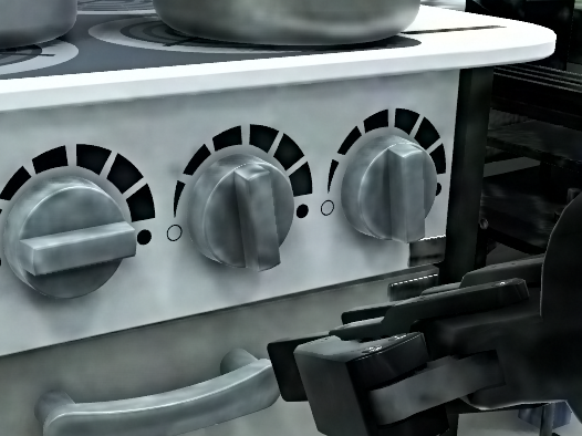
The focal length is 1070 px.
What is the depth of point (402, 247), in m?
0.46
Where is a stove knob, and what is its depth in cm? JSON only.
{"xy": [402, 180], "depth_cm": 42.5}
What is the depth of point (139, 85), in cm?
35.7
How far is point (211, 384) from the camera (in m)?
0.41
